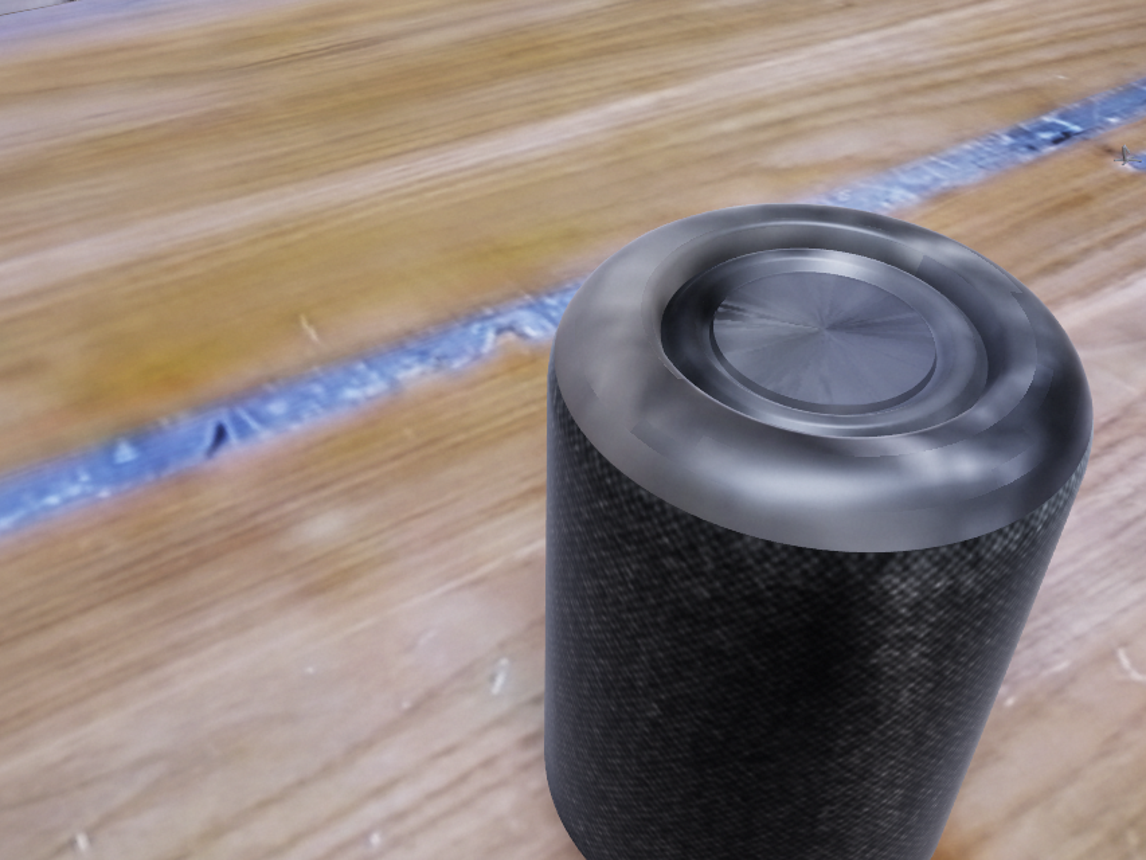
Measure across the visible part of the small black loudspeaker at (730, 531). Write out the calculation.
Real size ~ 7.1 cm
Edges: (545, 530), (1061, 534)
Size in pixels = sqrt((1061 - 545)**2 + (534 - 530)**2) = 516 px
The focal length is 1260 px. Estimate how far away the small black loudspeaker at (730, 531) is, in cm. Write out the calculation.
Distance = focal length * real size / size in pixels = 1260 * 7.1 / 516 = 17.3 cm
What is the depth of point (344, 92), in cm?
44.9
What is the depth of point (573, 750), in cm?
21.2
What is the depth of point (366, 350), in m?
0.338
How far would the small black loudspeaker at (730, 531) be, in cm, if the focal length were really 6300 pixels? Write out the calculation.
Distance = focal length * real size / size in pixels = 6300 * 7.1 / 516 = 86.7 cm
